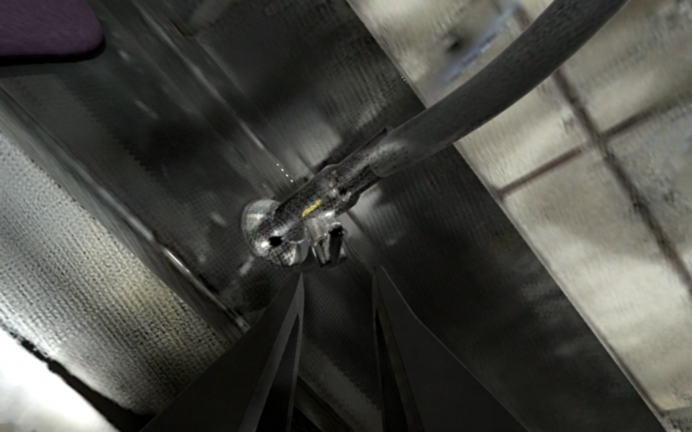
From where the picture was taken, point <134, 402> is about 20.7 cm away.
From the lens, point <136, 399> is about 20.8 cm away.
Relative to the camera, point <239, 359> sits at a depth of 7.5 cm.
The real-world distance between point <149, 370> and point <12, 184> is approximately 13.0 cm.
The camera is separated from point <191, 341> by 18.9 cm.
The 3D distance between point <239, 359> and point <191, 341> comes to 13.7 cm.
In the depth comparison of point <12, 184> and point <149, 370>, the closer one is point <12, 184>.
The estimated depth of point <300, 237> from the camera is 20.3 cm.
